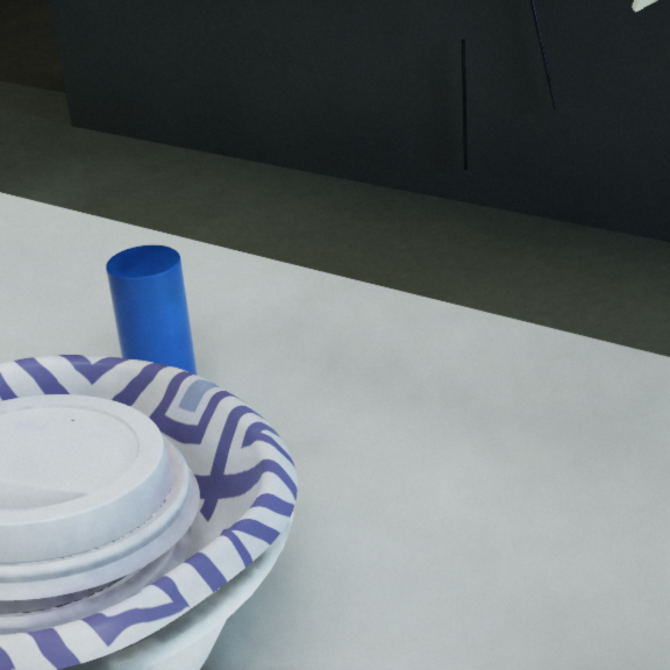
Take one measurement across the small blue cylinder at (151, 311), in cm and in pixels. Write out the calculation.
Real size ≈ 2.9 cm
Opposite edges: (115, 317), (188, 307)
Size in pixels = √((188 − 115)² + (317 − 307)²) = 74 px
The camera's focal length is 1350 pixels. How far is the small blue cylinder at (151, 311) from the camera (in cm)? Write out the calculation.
Depth = focal length × real size ÷ size in pixels = 1350 × 2.9 ÷ 74 = 52.9 cm
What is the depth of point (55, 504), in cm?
37.2
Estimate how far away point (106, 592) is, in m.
0.366
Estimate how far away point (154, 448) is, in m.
0.387
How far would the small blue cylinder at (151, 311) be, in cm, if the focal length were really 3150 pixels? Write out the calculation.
Depth = focal length × real size ÷ size in pixels = 3150 × 2.9 ÷ 74 = 123.4 cm
